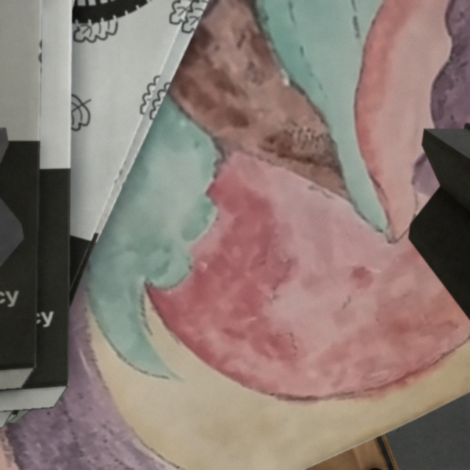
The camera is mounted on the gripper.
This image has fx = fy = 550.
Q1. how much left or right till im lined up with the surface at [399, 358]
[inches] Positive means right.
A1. 3.3

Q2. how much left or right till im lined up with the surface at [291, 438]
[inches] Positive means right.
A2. 1.2

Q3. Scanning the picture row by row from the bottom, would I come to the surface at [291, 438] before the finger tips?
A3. yes

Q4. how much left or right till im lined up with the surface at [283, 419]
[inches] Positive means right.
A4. 1.1

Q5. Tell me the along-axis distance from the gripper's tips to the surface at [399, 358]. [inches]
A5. 4.2

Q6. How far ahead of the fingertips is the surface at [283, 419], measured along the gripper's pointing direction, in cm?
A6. 9.4

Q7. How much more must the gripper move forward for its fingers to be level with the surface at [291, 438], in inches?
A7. 3.7

